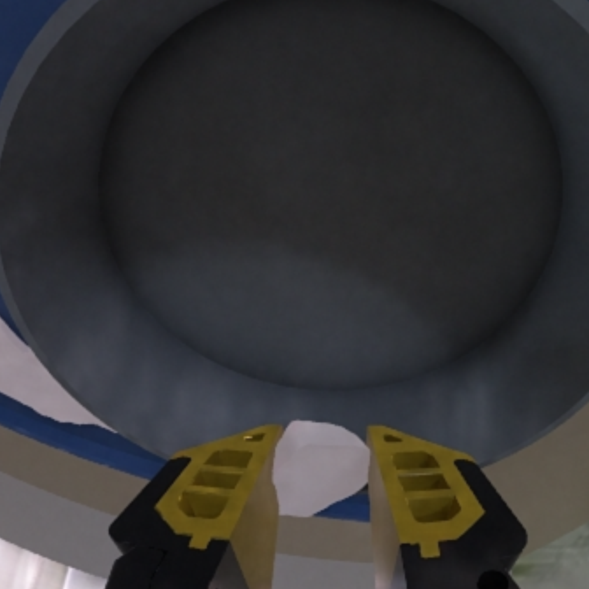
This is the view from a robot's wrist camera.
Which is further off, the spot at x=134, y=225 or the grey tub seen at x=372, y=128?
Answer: the spot at x=134, y=225
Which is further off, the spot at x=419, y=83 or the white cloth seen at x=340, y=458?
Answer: the white cloth seen at x=340, y=458
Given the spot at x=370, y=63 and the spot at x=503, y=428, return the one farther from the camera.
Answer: the spot at x=503, y=428
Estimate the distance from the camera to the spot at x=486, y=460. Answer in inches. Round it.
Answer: about 5 in
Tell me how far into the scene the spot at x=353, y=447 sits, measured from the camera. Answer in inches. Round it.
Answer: about 5 in
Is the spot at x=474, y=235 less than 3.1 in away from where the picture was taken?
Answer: no
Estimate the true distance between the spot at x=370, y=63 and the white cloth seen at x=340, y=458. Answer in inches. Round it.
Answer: about 4 in
